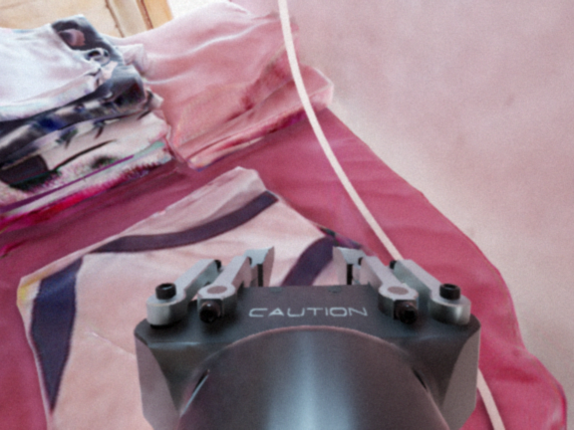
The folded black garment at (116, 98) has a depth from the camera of 10.6 in.
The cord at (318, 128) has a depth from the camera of 9.5 in.
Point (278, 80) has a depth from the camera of 13.2 in.
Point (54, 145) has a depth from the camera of 10.2 in.
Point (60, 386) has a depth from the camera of 7.9 in.
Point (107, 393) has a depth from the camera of 7.8 in.
